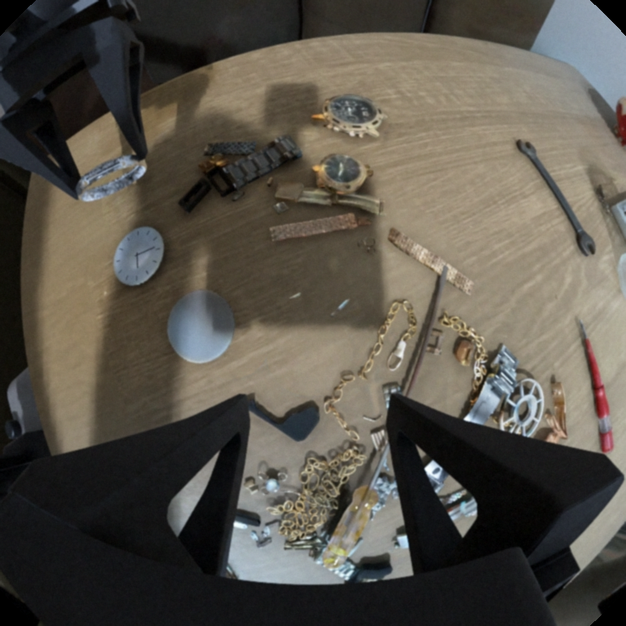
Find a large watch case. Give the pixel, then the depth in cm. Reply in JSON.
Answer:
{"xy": [349, 117], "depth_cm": 18.3}

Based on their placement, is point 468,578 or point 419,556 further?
point 419,556

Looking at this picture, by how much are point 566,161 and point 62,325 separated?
0.513 metres

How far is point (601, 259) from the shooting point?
0.590 ft

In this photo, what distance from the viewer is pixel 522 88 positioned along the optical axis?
0.224 metres

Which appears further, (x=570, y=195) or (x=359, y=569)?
(x=570, y=195)

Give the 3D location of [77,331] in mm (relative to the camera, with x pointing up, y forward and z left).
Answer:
(-14, 165, 176)

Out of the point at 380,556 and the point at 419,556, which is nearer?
the point at 419,556

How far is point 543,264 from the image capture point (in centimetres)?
17.7

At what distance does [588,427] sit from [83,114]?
1.685 m

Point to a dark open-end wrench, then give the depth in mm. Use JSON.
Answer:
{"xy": [562, 201], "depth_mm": 185}

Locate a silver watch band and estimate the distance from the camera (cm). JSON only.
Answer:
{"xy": [493, 388], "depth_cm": 15.4}

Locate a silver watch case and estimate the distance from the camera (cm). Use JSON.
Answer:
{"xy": [112, 170], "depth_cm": 11.6}

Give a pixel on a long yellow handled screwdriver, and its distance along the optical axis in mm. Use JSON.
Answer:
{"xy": [332, 551], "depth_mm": 125}

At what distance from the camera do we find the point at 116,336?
16.5 centimetres

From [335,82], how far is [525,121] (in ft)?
0.710

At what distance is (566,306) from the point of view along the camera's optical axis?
0.171 meters

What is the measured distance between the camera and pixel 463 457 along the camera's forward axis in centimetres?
4.6

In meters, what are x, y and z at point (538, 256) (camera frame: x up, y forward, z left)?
(0.045, 0.178, -0.180)

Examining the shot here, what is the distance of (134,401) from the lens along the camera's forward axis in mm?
157

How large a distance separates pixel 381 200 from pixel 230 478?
0.585ft

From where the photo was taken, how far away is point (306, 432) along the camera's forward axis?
15.1cm
